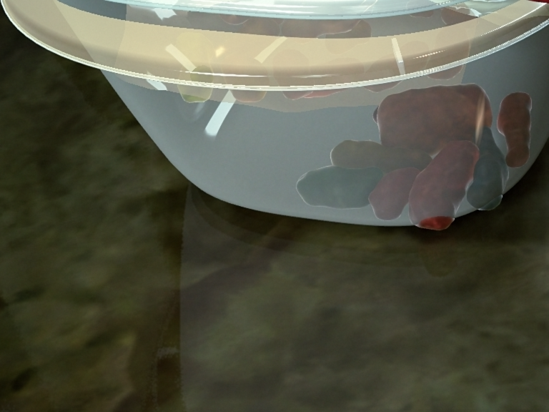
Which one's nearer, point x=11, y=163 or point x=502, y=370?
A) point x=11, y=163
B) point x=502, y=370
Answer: B
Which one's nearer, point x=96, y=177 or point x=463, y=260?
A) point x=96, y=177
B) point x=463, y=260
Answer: B
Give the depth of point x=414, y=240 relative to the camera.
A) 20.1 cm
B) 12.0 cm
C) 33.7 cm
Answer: C
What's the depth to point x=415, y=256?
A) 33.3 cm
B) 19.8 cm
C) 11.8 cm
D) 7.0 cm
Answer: A
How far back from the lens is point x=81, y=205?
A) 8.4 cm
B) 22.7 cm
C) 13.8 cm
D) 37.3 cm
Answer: D
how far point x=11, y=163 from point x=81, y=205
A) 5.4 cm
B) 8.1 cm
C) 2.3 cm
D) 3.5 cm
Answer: D
